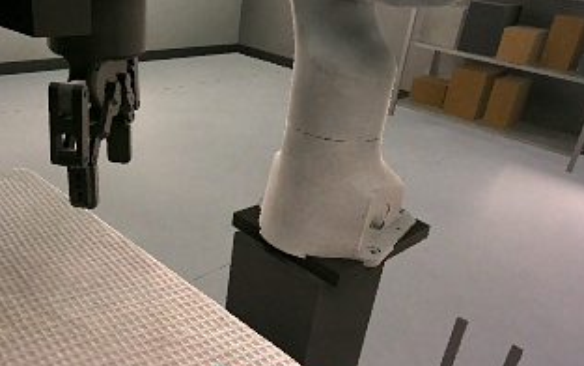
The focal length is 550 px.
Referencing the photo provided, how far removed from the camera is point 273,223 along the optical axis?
0.650 meters

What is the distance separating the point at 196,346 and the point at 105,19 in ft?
0.939

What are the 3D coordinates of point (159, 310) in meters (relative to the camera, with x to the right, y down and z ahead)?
(-0.129, 0.125, 0.521)

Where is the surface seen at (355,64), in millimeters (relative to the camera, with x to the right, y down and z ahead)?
(62, -118, 566)

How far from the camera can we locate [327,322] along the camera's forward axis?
662 millimetres

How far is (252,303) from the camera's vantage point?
69.6 centimetres

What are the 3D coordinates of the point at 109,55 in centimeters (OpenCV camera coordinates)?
(-13.2, -9.2, 38.8)

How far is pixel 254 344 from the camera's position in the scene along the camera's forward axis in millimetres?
498

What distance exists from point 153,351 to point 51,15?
0.343m

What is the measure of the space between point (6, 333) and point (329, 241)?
1.135 ft

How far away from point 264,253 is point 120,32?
347 millimetres

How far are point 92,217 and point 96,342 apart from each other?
0.768ft

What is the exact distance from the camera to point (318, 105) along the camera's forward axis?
58.4 cm

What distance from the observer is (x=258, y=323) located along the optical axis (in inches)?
27.45

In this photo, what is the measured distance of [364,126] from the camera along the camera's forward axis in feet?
1.944

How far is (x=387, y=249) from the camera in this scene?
666 millimetres

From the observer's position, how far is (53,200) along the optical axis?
27.06 inches

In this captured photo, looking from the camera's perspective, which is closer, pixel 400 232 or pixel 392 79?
pixel 392 79

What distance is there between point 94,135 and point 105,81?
44mm
